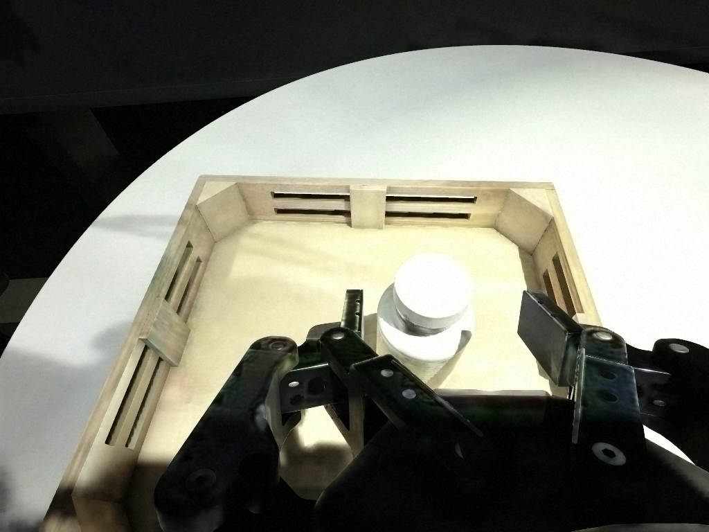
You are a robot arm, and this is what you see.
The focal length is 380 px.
**Question:** Estimate depth: the spot at (699, 96).
**Answer:** Roughly 46.1 centimeters.

**Question:** Estimate depth: the white lid near (428, 294).
**Answer:** Roughly 18.9 centimeters.

**Question:** Estimate depth: the spot at (82, 154).
**Answer:** Roughly 102.8 centimeters.

**Question:** Estimate depth: the spot at (391, 240).
**Answer:** Roughly 34.2 centimeters.

**Question:** Estimate depth: the spot at (77, 358).
**Answer:** Roughly 28.8 centimeters.

**Question:** Estimate depth: the spot at (124, 477).
**Answer:** Roughly 23.0 centimeters.

**Question:** Depth to the spot at (320, 407), please.
**Answer:** It's 25.8 centimeters away.

